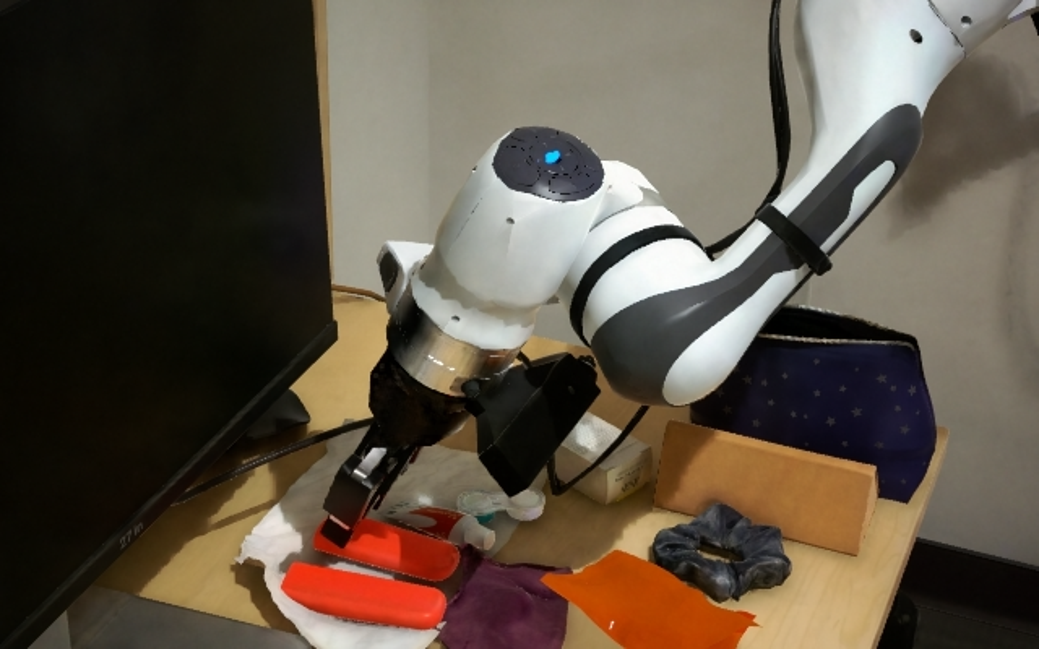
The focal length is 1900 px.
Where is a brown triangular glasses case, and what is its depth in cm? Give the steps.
Location: (737, 471)
Endpoints: (659, 463), (873, 513)
Size in the image = √((873 - 659)² + (513 - 463)²) = 220 px
Physical size ≈ 16.5 cm
Depth = focal length × physical size / size in the image = 1900 × 16.5 / 220 = 142.5 cm
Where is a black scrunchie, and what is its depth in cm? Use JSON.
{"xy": [679, 560], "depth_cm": 137.0}
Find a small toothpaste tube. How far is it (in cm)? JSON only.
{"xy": [440, 524], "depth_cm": 140.0}
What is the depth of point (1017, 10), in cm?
121.9
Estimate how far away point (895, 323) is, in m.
2.399
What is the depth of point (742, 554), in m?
1.390
